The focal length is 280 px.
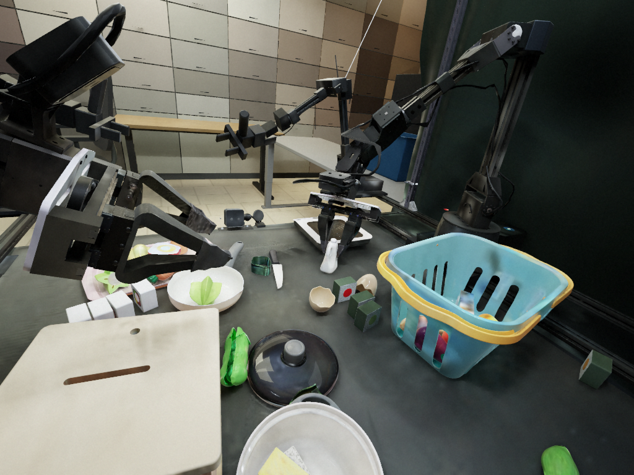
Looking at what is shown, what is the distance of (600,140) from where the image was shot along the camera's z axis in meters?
0.613

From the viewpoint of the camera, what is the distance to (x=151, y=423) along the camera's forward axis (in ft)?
0.634

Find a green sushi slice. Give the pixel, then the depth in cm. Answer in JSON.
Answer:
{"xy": [601, 370], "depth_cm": 38.8}

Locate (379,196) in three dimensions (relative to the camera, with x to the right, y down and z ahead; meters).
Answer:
(0.245, -0.160, 1.121)

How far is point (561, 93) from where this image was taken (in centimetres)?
66.1

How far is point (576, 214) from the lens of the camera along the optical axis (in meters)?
0.609

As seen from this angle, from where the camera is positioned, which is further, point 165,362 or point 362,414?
point 362,414

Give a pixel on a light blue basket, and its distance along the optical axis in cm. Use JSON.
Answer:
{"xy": [462, 258], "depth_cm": 53.0}

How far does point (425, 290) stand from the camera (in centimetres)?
34.5

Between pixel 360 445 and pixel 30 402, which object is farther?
pixel 360 445

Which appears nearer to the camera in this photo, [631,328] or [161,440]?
[161,440]

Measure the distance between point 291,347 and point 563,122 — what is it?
2.681 ft

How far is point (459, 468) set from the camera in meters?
0.289

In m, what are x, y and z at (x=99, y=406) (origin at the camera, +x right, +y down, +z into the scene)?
(-0.152, 0.118, 0.199)

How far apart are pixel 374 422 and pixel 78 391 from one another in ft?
0.927

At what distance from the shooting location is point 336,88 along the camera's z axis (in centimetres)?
84.3

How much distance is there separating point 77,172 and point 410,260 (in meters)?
0.411

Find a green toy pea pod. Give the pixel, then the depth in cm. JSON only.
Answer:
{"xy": [238, 372], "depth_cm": 32.9}

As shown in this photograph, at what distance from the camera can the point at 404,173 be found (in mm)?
1568

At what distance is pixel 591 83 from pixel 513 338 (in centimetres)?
66.6
